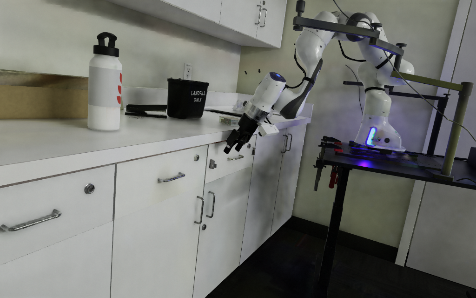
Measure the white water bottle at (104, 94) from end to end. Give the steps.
Real size ≈ 28.1 cm
Endpoints: (103, 130), (106, 32)
Size in the image = √((106 - 103)² + (130 - 32)²) = 98 px
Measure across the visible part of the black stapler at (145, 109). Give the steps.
Real size ≈ 16.0 cm
Endpoints: (126, 109), (165, 111)
Size in the image = √((165 - 126)² + (111 - 109)²) = 39 px
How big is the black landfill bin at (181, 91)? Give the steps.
Real size ≈ 16.8 cm
Endpoints: (182, 119), (188, 80)
Size in the image = √((188 - 182)² + (119 - 80)²) = 39 px
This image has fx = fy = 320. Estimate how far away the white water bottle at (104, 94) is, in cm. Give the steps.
Distance from the camera = focal length · real size / size in the image = 320 · 28.1 / 98 = 91.8 cm
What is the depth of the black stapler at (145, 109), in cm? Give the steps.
Distance from the camera = focal length · real size / size in the image = 320 · 16.0 / 39 = 131.3 cm
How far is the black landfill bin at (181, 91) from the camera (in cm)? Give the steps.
Distance from the camera = focal length · real size / size in the image = 320 · 16.8 / 39 = 137.8 cm
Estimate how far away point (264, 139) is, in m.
1.686
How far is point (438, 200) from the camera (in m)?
2.002
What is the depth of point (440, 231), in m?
2.018
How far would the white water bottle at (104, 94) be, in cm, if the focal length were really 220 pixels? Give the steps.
Distance from the camera = focal length · real size / size in the image = 220 · 28.1 / 98 = 63.1 cm
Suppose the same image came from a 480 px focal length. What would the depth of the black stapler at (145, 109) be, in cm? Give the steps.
Distance from the camera = focal length · real size / size in the image = 480 · 16.0 / 39 = 196.9 cm
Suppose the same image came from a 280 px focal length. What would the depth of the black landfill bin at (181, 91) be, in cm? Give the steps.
Distance from the camera = focal length · real size / size in the image = 280 · 16.8 / 39 = 120.6 cm
